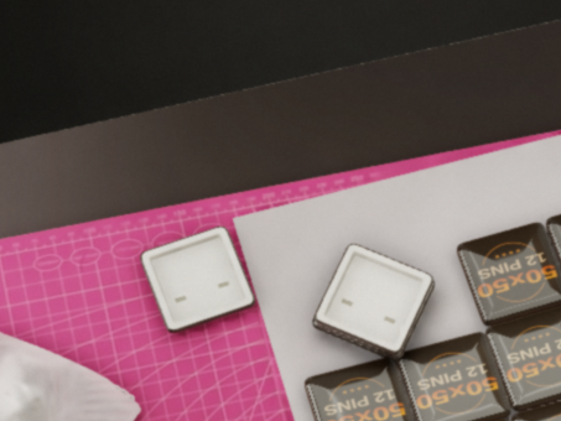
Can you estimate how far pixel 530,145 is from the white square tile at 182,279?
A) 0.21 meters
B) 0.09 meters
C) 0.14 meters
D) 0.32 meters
A) 0.21 meters
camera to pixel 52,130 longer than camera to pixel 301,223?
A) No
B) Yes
B) Yes
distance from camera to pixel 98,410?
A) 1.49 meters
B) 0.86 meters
A) 1.49 meters
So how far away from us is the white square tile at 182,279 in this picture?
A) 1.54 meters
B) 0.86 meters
A) 1.54 meters
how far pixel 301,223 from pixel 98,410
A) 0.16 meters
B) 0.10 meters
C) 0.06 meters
A) 0.16 meters
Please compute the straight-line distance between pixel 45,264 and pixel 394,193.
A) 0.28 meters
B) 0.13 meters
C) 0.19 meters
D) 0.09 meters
C) 0.19 meters
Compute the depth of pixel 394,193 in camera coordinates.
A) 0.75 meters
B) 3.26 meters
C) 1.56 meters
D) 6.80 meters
C) 1.56 meters
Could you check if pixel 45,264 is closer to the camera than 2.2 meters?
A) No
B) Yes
B) Yes
